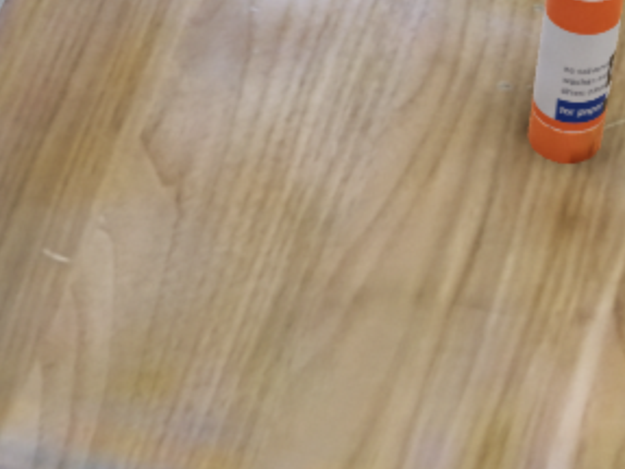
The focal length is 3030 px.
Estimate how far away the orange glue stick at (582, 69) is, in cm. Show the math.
Physical size: about 2.5 cm
Endpoints: (538, 63), (611, 73)
Size in pixels = sqrt((611 - 538)^2 + (73 - 63)^2) = 74 px
Distance from the camera = focal length * physical size / size in pixels = 3030 * 2.5 / 74 = 102.4 cm
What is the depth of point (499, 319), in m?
1.004
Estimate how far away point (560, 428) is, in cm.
97.0
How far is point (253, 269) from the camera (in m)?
1.014
